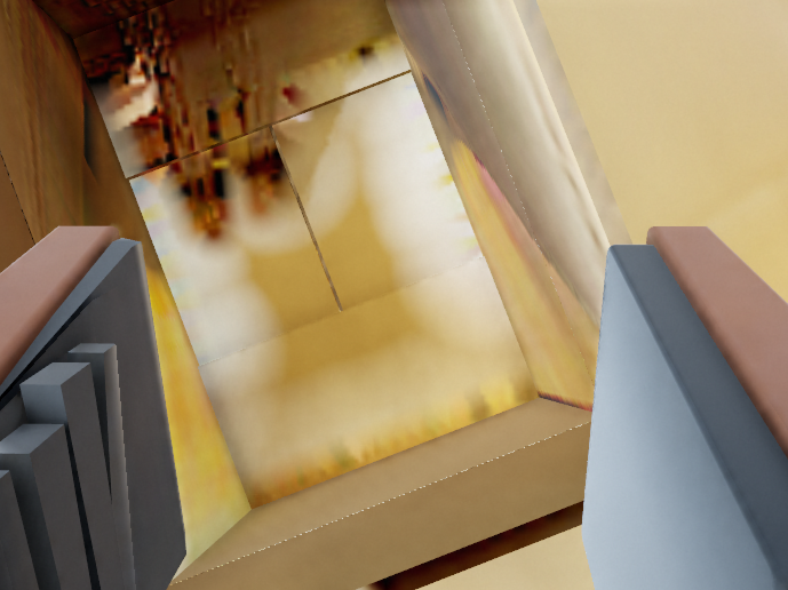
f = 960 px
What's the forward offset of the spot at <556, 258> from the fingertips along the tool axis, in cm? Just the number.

7.2

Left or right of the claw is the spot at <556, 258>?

right

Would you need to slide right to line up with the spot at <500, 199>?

yes

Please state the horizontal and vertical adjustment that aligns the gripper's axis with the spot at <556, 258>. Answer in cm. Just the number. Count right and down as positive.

(2.3, 1.7)

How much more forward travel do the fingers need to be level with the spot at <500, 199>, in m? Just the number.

0.104

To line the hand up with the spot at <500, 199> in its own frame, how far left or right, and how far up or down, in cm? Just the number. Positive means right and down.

(1.8, 1.8)

